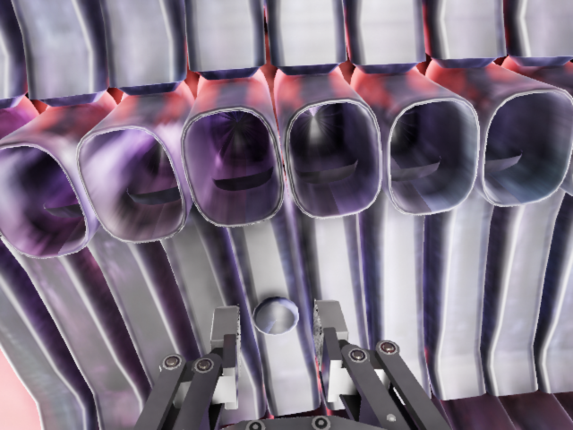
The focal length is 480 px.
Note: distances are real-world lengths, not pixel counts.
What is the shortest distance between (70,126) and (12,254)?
0.228 feet

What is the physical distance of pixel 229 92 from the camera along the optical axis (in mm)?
131

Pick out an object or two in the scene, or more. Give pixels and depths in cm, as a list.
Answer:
- small round cap [273, 314]: 18.0 cm

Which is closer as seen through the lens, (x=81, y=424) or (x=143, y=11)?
(x=143, y=11)

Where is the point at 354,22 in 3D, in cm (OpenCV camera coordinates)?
(2.0, -5.7, 14.2)

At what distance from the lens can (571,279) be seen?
7.50 inches

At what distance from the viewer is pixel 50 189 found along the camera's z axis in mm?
151

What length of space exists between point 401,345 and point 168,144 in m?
0.13

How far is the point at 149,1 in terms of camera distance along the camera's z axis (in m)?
0.14

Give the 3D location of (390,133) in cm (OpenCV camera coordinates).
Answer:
(2.6, -2.1, 12.1)

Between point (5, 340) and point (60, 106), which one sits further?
point (5, 340)

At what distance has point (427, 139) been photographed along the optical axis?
15.8cm

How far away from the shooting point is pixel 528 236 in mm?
179

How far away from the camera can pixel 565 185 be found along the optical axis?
13.6 cm

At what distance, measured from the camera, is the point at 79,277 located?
0.565ft

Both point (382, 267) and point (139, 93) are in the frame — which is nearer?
point (139, 93)

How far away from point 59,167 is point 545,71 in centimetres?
15.7

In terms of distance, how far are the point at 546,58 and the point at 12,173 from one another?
0.525 feet
